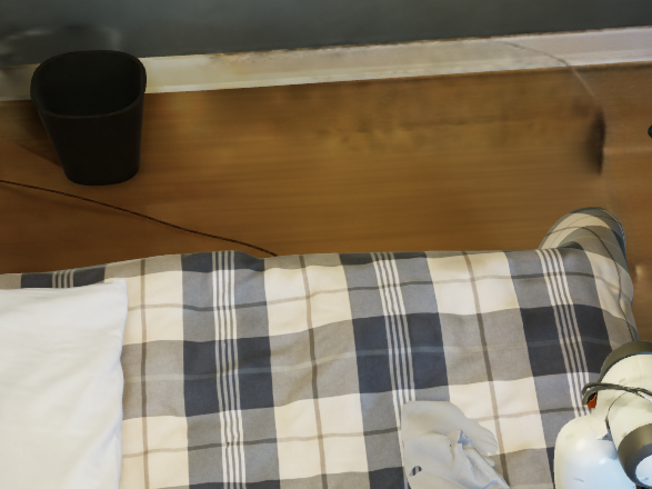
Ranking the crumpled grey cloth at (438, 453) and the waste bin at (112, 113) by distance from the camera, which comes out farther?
The waste bin.

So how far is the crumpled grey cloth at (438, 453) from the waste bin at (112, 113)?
About 1.4m.

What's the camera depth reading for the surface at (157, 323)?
About 3.6m.

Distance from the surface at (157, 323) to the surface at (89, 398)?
About 0.2m.

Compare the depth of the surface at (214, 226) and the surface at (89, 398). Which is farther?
The surface at (214, 226).

